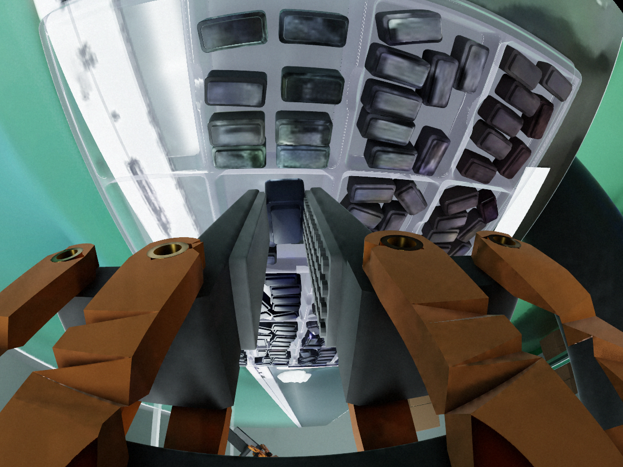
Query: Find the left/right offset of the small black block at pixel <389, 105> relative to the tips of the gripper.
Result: right: 4.8 cm
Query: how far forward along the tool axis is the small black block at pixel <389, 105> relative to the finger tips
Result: 2.8 cm
